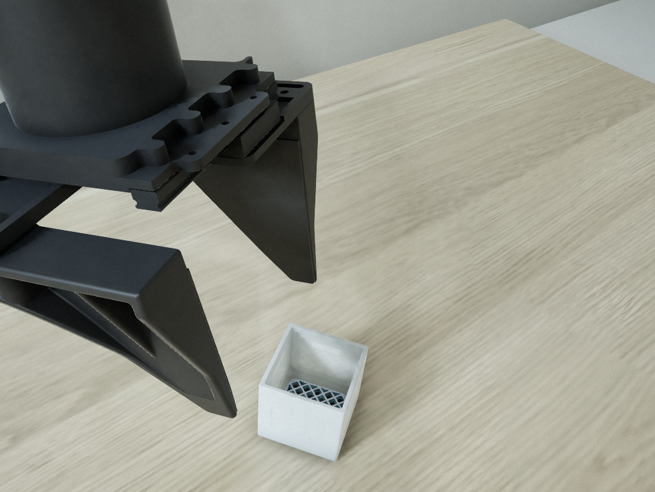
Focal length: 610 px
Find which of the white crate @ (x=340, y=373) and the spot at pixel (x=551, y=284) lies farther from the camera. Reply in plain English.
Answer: Of the white crate @ (x=340, y=373) and the spot at pixel (x=551, y=284), the one with the larger depth is the spot at pixel (x=551, y=284).
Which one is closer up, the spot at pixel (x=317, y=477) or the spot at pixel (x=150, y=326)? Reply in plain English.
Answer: Comparing how far the spot at pixel (x=317, y=477) and the spot at pixel (x=150, y=326) are from the camera, the nearer is the spot at pixel (x=150, y=326).
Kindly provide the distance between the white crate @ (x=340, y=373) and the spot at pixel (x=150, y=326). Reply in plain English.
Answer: The spot at pixel (x=150, y=326) lies at a distance from the white crate @ (x=340, y=373) of about 14.9 cm.
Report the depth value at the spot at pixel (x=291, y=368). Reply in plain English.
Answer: Along the camera's viewing axis, the spot at pixel (x=291, y=368) is 30.6 cm out.
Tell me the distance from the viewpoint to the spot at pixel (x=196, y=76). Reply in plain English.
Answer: The depth at the spot at pixel (x=196, y=76) is 21.4 cm.
